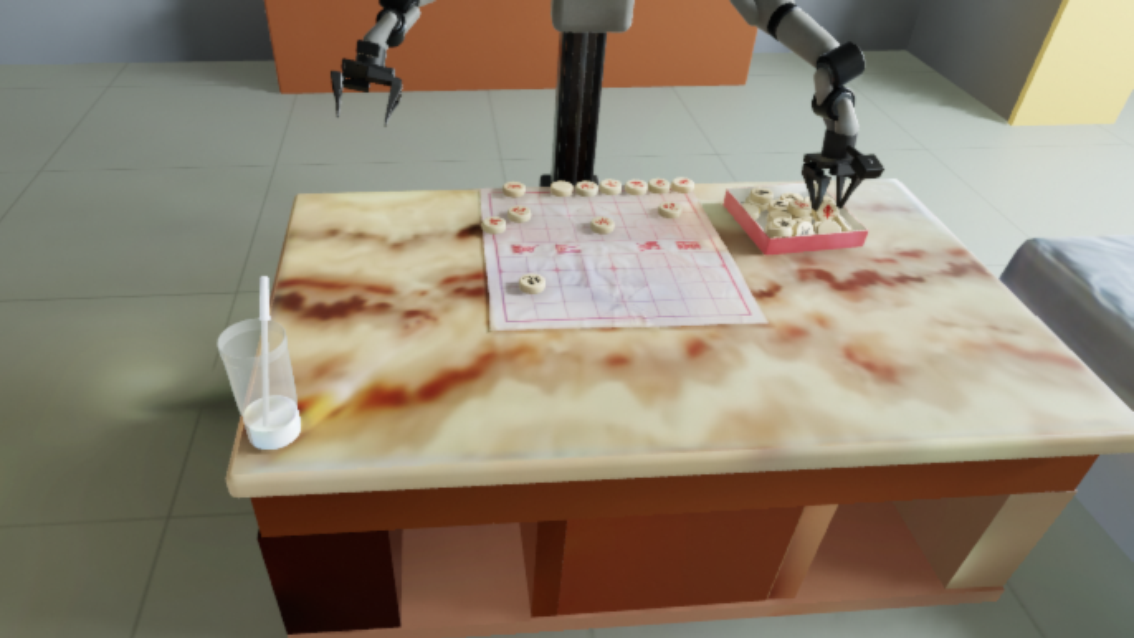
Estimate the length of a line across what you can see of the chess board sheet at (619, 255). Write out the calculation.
Physical size ≈ 45.1 cm
Edges: (486, 259), (730, 253)
Size in pixels = √((730 − 486)² + (259 − 253)²) = 244 px
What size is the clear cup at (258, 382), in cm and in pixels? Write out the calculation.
Physical size ≈ 14.3 cm
Edges: (248, 319), (266, 427)
Size in pixels = √((266 − 248)² + (427 − 319)²) = 109 px
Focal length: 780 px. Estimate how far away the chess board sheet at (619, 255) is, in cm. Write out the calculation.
Distance = focal length × physical size / size in pixels = 780 × 45.1 / 244 = 144.2 cm
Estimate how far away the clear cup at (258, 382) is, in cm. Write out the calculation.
Distance = focal length × physical size / size in pixels = 780 × 14.3 / 109 = 102.3 cm
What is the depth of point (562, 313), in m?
1.288
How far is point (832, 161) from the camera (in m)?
1.422
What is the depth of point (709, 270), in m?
1.392
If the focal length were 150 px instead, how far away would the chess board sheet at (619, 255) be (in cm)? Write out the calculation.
Distance = focal length × physical size / size in pixels = 150 × 45.1 / 244 = 27.7 cm
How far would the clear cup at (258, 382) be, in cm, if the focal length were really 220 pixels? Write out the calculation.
Distance = focal length × physical size / size in pixels = 220 × 14.3 / 109 = 28.9 cm
